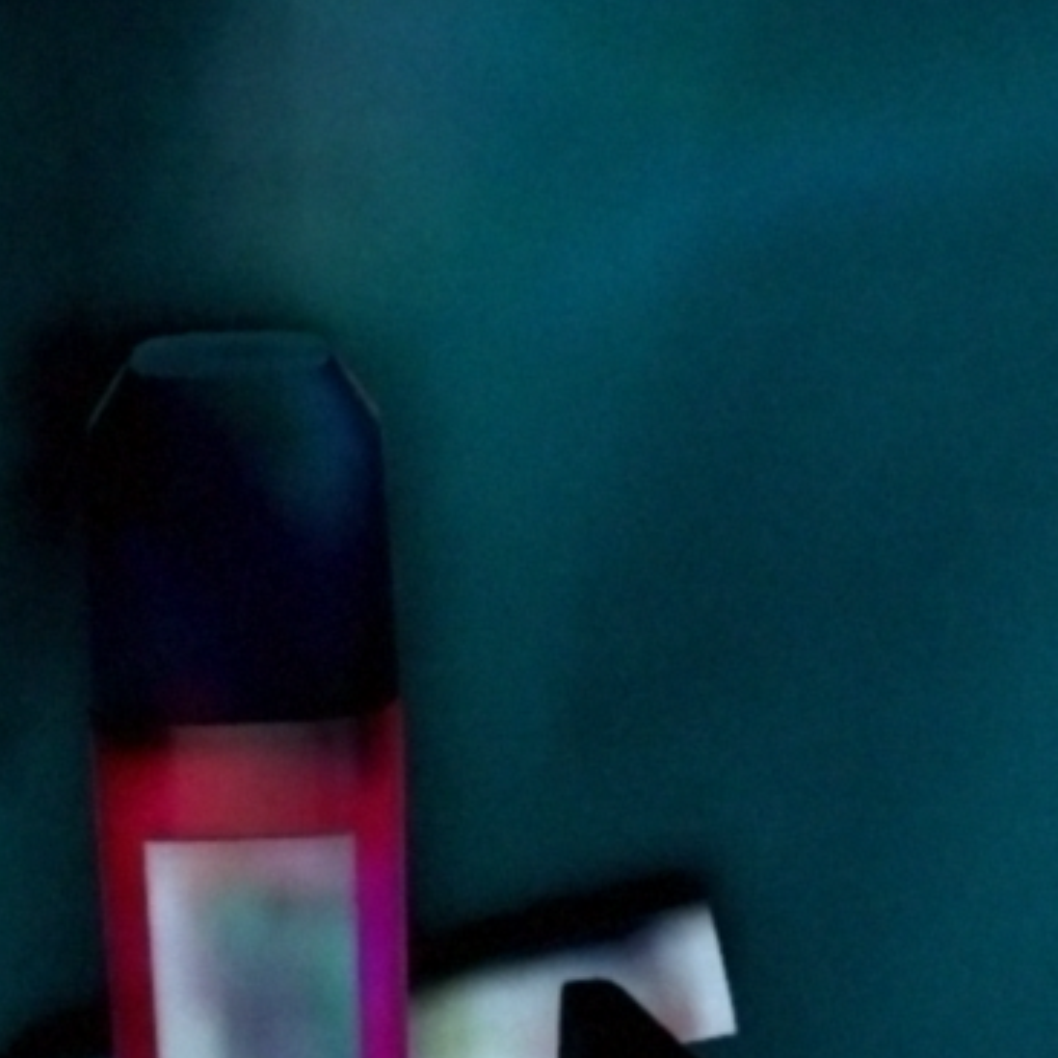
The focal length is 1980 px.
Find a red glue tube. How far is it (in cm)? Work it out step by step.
Pixel: (278, 955)
Edge pixels: (107, 955), (407, 946)
Size in the image = √((407 - 107)² + (955 - 946)²) = 300 px
True size ≈ 1.9 cm
Distance from the camera = focal length · true size / size in the image = 1980 · 1.9 / 300 = 12.5 cm
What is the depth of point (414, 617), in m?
0.127
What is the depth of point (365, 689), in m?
0.116
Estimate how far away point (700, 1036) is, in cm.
13.7
